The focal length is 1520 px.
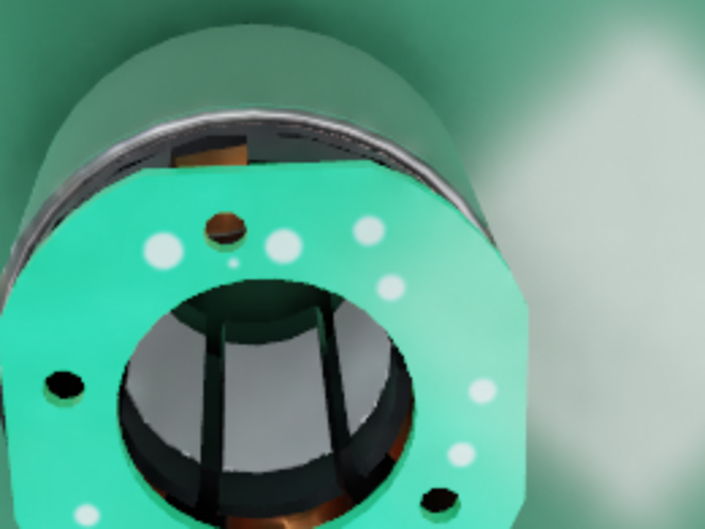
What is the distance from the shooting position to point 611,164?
16.2 centimetres

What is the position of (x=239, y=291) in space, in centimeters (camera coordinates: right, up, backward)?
(-1.2, -0.3, -16.5)

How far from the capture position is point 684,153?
0.162 meters

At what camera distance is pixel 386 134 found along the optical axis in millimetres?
123

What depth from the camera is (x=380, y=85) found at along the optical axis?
0.137m

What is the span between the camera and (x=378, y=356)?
13.6 centimetres

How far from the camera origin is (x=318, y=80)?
0.425ft

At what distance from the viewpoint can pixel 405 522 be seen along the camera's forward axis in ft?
0.408

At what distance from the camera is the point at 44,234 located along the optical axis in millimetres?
125

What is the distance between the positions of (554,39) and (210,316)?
0.154 feet

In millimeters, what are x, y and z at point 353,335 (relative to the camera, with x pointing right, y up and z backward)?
(0, -7, -147)

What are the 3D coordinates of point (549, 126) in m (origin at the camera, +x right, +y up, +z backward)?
(0.020, 0.014, -0.160)

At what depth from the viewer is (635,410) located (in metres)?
0.174
